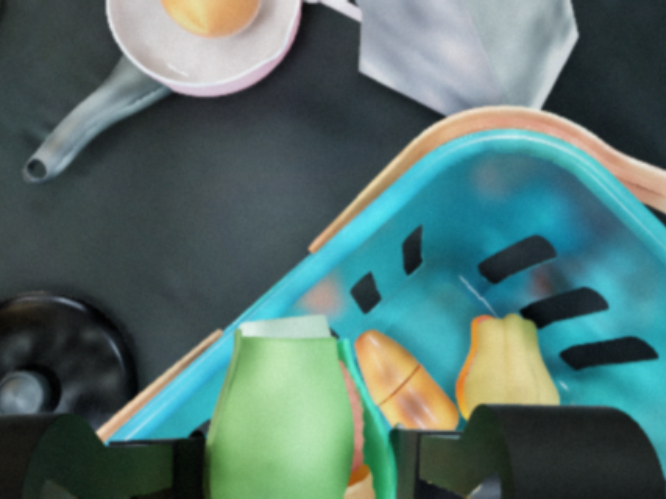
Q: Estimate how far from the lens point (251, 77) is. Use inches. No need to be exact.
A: It's roughly 12 inches from the lens.
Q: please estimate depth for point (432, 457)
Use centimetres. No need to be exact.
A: 11 centimetres, roughly.
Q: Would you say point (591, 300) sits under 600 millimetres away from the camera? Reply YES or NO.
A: YES.
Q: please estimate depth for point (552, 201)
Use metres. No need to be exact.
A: Depth: 0.22 metres.
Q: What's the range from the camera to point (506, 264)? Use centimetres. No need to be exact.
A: Maybe 32 centimetres.
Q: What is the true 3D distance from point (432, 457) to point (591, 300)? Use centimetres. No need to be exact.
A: 25 centimetres or so.
